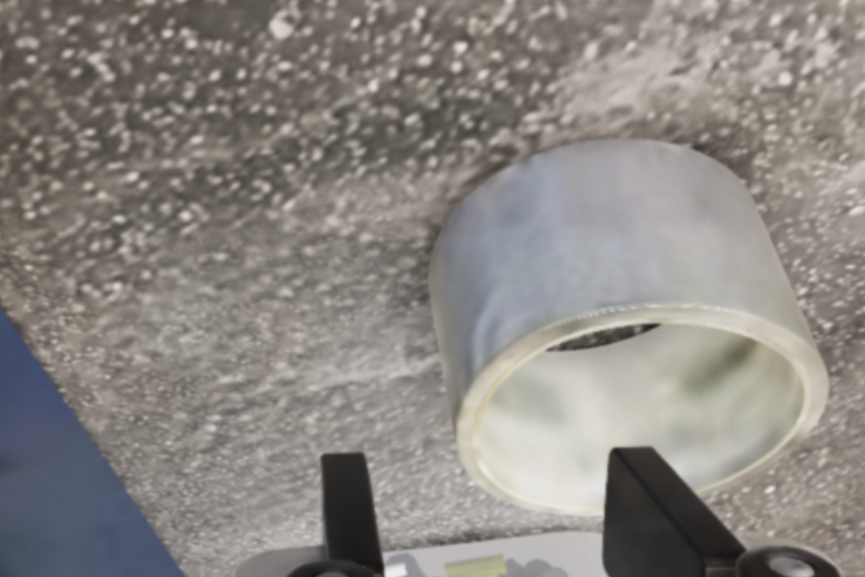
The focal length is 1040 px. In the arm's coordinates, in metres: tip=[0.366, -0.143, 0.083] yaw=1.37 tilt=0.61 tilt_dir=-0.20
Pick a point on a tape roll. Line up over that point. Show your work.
Tape roll: at (734, 377)
Where the gripper would land: (427, 120)
Offset right in the image ≈ 0.079 m
Offset up in the image ≈ -0.058 m
Image right, in the arm's axes = (cos(yaw), sin(yaw)) = (cos(1.37), sin(1.37)) = (0.199, 0.980)
Image up, in the arm's axes = (-sin(yaw), cos(yaw)) = (-0.980, 0.199)
Move = offset right × image right + offset up × image up = 0.079 × (0.199, 0.980) + (-0.058) × (-0.980, 0.199) = (0.073, 0.066) m
New position = tip + move = (0.366, -0.143) + (0.073, 0.066) = (0.439, -0.077) m
Length of the move = √(0.073² + 0.066²) = 0.098 m
Lined up already (within 0.02 m)? 0.098 ≥ 0.02, so no
